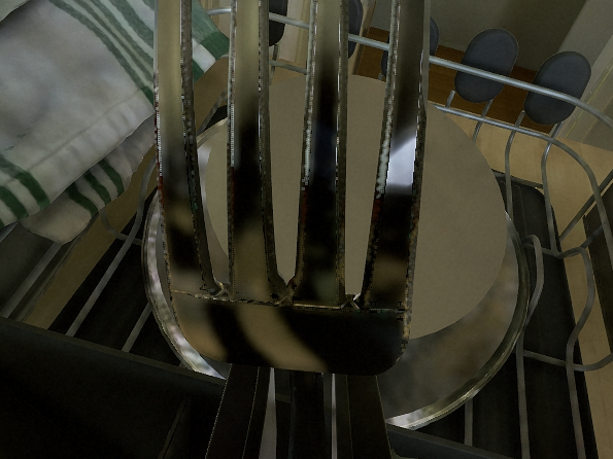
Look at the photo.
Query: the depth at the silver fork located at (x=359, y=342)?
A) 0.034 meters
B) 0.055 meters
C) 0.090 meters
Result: B) 0.055 meters
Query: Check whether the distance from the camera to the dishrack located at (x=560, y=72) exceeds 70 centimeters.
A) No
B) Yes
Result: A) No
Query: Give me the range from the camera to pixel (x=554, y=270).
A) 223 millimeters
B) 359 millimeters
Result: B) 359 millimeters
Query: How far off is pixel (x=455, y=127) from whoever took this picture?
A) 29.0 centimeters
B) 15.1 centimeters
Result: A) 29.0 centimeters
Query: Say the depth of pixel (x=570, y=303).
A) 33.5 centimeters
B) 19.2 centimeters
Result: A) 33.5 centimeters
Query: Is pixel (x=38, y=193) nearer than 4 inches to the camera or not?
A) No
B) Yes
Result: A) No
